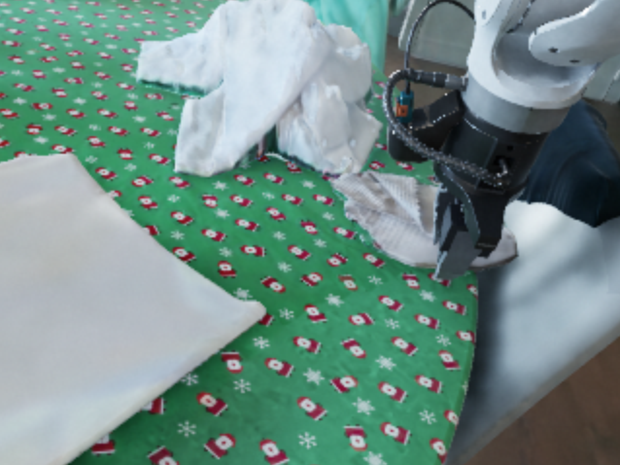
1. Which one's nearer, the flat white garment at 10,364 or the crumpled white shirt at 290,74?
the flat white garment
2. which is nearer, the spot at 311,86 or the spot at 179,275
the spot at 179,275
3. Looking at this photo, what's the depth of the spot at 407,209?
72.1 cm
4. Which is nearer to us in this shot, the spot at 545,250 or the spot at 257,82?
the spot at 545,250
